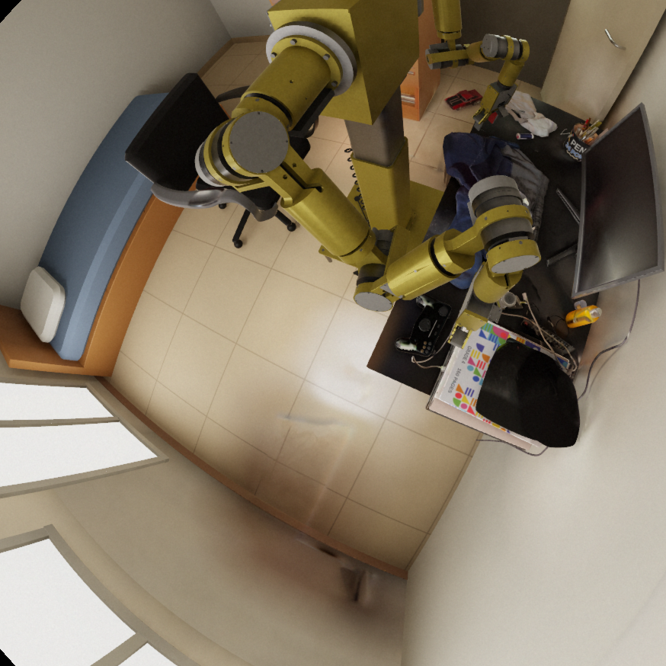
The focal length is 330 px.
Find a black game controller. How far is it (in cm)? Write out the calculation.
Position in the image: (430, 328)
Edges: (412, 353), (437, 299)
Size in pixels = sqrt((437 - 412)^2 + (353 - 299)^2) = 60 px
Actual size: about 15.1 cm
Distance from the camera = focal length * actual size / size in pixels = 330 * 15.1 / 60 = 83.0 cm
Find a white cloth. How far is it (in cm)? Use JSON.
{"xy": [524, 108], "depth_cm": 90.8}
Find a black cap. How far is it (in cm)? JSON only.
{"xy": [537, 395], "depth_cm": 66.3}
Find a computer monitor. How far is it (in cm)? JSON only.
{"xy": [614, 249], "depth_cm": 59.4}
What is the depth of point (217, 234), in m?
1.871
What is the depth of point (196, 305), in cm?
181.8
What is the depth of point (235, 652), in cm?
58.7
